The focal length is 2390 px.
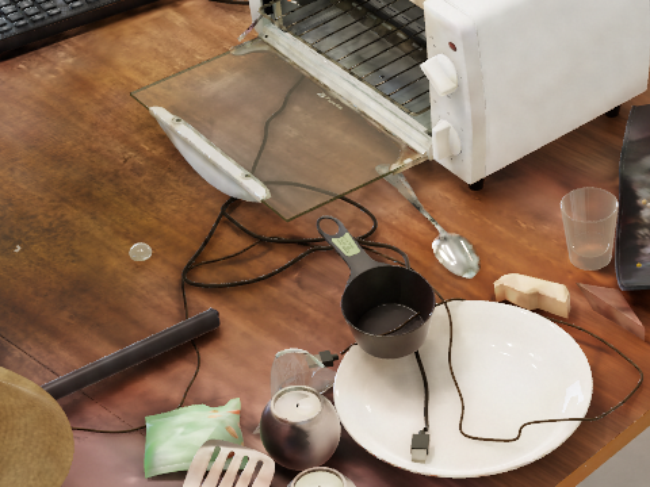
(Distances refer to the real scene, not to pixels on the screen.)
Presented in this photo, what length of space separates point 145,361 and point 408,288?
0.809ft

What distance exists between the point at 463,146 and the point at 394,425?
0.33 meters

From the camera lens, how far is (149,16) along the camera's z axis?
258.1cm

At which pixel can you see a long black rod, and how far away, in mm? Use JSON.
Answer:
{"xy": [106, 371], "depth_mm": 2107}

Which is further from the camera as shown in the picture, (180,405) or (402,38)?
(402,38)

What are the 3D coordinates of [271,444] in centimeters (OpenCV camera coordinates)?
(-4.5, 16.8, 199.5)

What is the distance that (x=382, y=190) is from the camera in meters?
2.31

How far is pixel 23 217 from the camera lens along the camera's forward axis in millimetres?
2324

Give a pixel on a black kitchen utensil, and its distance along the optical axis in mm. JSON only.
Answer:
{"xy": [396, 290], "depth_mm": 2116}

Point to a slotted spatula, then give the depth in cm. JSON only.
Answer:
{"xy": [240, 452], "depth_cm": 200.0}

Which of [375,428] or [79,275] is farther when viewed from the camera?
[79,275]

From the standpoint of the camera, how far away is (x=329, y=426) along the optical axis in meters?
1.99

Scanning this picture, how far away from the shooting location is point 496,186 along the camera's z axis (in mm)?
2301

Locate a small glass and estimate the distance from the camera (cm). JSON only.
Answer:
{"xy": [593, 217], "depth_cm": 220.0}

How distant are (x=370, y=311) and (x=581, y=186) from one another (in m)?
0.29

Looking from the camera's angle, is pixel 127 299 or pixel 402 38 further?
pixel 402 38

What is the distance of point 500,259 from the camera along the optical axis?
2.21m

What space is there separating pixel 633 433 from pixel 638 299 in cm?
16.4

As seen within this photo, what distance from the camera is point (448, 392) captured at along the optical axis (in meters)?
2.07

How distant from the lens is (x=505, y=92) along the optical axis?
7.300 feet

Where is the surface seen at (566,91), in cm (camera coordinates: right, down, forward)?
(23.1, -14.6, 227.8)
